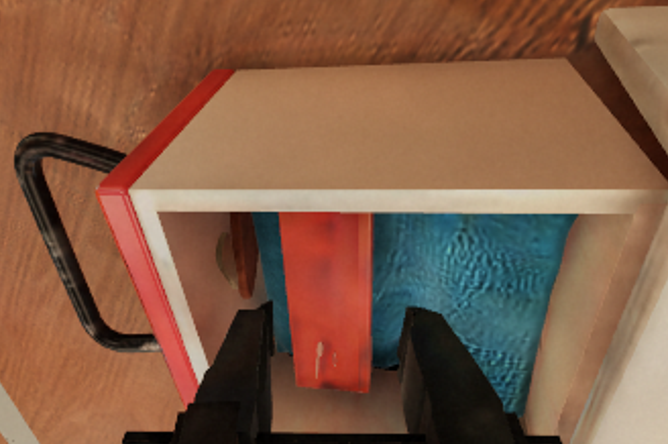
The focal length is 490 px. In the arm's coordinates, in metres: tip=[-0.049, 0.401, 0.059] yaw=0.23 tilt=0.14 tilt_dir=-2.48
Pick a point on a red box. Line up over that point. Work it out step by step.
Red box: pixel (343, 253)
Spot straight below the gripper: (342, 293)
Error right in the picture ≈ 0.000 m
Error up in the picture ≈ 0.015 m
Picture right, in the arm's axes = (cos(yaw), sin(yaw)) = (cos(0.23), sin(0.23)) = (0.974, 0.228)
Picture up, in the arm's axes = (-sin(yaw), cos(yaw)) = (-0.228, 0.974)
Move = error right * picture right + error up * picture up = 0.000 * (0.974, 0.228) + 0.015 * (-0.228, 0.974) = (-0.003, 0.015) m
Target = tip + move = (-0.049, 0.401) + (-0.003, 0.015) = (-0.052, 0.416) m
Length of the move = sqrt((-0.003)^2 + 0.015^2) = 0.015 m
Already lined up (within 0.02 m)? 0.015 < 0.02, so yes
